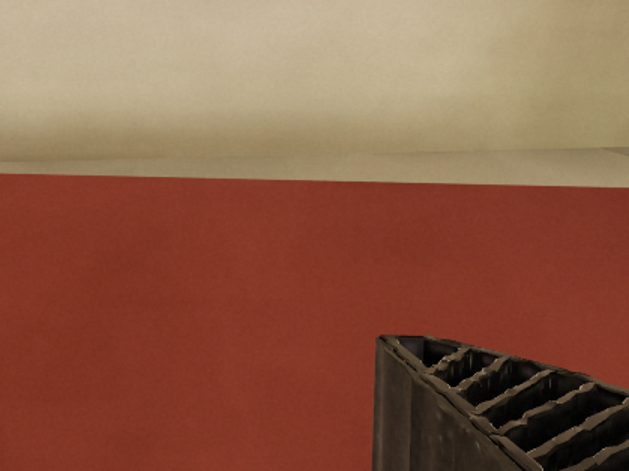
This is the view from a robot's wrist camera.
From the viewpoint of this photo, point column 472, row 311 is twenty centimetres away.
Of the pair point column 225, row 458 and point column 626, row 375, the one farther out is point column 626, row 375.
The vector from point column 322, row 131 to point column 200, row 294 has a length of ten centimetres.
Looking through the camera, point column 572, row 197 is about twenty-three centimetres away.
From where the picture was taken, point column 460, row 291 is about twenty centimetres away.
